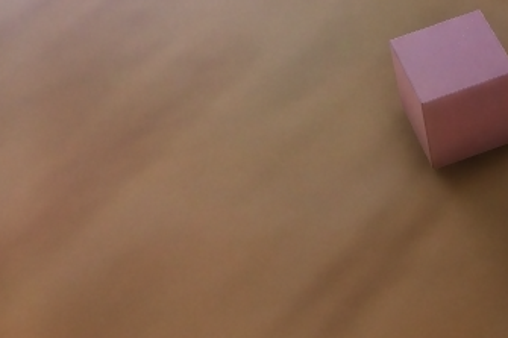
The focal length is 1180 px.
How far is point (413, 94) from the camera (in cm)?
35.0
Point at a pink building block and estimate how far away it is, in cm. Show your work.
Position in the image: (463, 64)
Opposite edges: (436, 24), (482, 152)
Apparent size = sqrt((482 - 436)^2 + (152 - 24)^2) = 136 px
True size ≈ 4.2 cm
Depth = focal length * true size / apparent size = 1180 * 4.2 / 136 = 36.4 cm
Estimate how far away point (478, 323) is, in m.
0.324
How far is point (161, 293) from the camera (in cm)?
35.0
